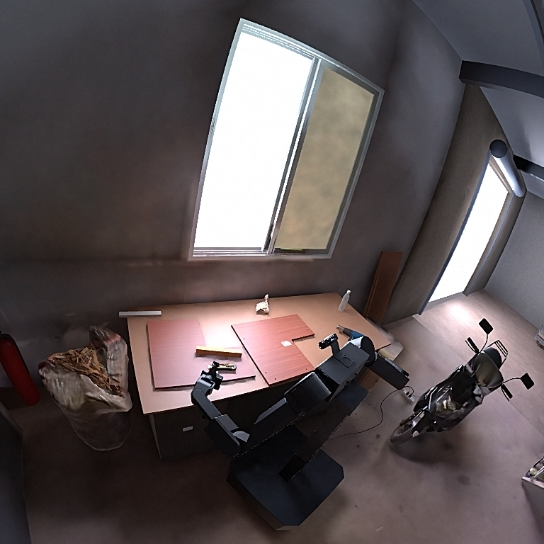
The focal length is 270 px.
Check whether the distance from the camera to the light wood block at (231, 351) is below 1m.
no
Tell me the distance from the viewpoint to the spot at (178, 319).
1.63m
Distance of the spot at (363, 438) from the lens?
1.97m
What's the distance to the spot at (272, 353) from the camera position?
1.59m
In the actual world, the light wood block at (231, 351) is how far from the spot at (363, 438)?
1.53m
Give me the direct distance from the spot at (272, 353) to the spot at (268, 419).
0.73m
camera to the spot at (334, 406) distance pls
0.99m
